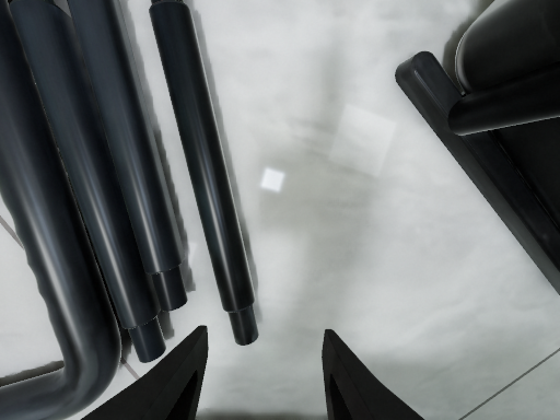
Prompt: Check whether pixel x=4, y=200 lies at a greater depth than pixel x=236, y=19.
[A] No
[B] Yes
Response: [A]

Prompt: Let me know the depth of the black support pole located at x=212, y=193.
[A] 0.201 metres
[B] 0.058 metres
[C] 0.374 metres
[D] 0.108 metres
Response: [A]

Prompt: What distance separates pixel x=336, y=419 from the camera?
[A] 0.086 metres
[B] 0.763 metres
[C] 0.178 metres
[D] 0.368 metres
Response: [A]

Prompt: Please identify which of pixel x=279, y=103 and pixel x=92, y=60 is nearest the camera.
[A] pixel x=279, y=103
[B] pixel x=92, y=60
Response: [B]

Prompt: Pixel x=22, y=350 — depth?
[A] 0.221 metres
[B] 0.438 metres
Response: [A]

